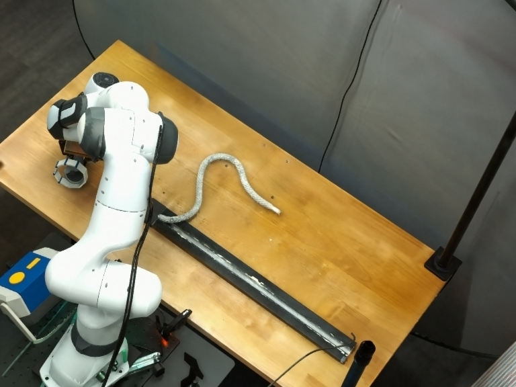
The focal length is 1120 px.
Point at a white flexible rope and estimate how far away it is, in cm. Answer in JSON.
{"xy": [241, 175], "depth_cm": 309.9}
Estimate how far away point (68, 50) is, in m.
4.218
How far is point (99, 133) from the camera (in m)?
2.343
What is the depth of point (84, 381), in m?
2.590
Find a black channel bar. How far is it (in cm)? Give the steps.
Pixel: (288, 305)
Endpoints: (237, 289), (252, 268)
Span in the image = √((252 - 237)² + (289 - 268)²) = 26 px
Real span ≈ 7.1 cm
Distance from the camera = focal length × real span / span in the image = 1120 × 7.1 / 26 = 305.8 cm
